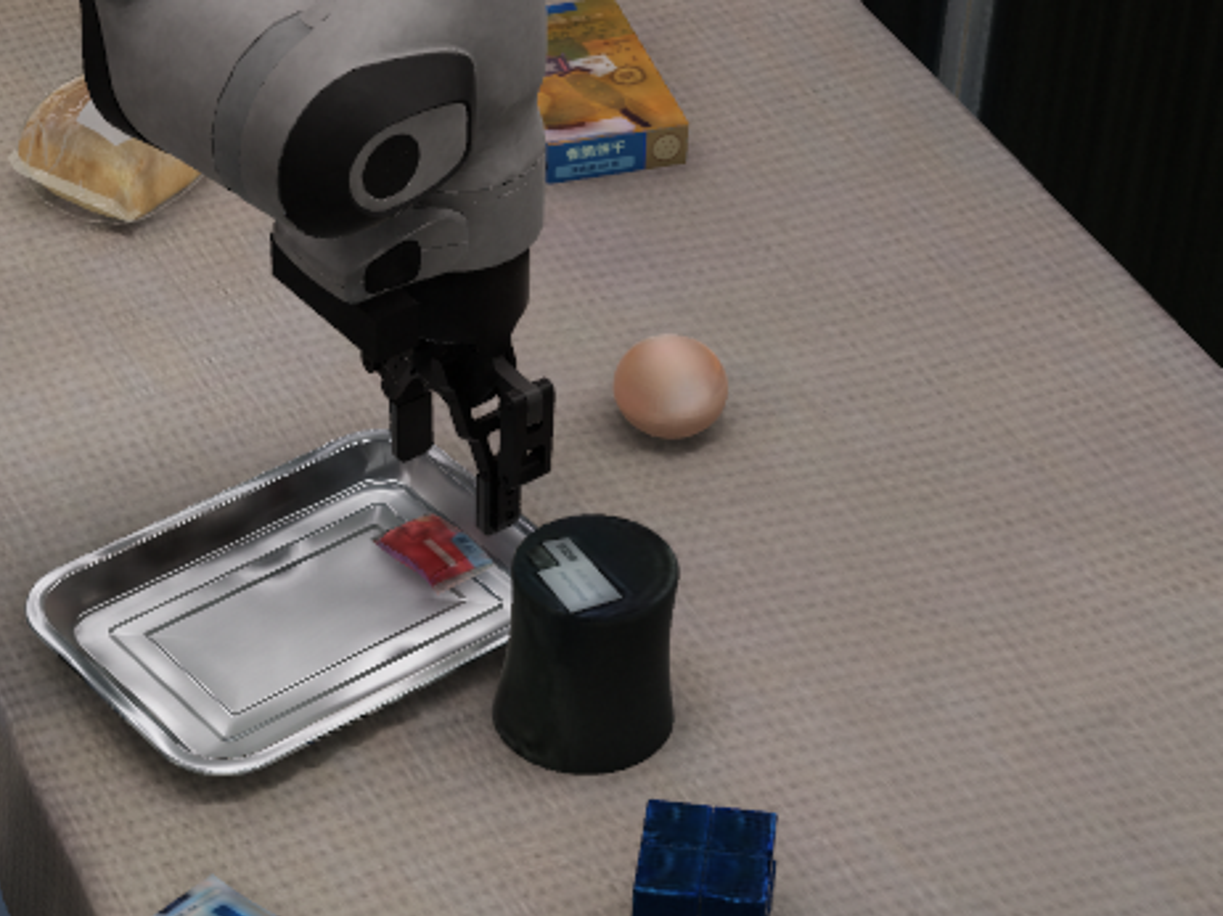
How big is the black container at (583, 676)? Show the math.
Actual size ~ 12.8 cm
Edges: (581, 775), (590, 514)
Size in pixels = sqrt((590 - 581)**2 + (775 - 514)**2) = 261 px
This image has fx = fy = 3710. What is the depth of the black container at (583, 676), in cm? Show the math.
Depth = focal length * actual size / size in pixels = 3710 * 12.8 / 261 = 181.9 cm
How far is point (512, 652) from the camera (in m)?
1.812
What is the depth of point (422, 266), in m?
1.762
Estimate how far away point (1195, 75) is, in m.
2.605
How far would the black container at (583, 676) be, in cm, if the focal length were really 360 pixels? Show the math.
Depth = focal length * actual size / size in pixels = 360 * 12.8 / 261 = 17.7 cm
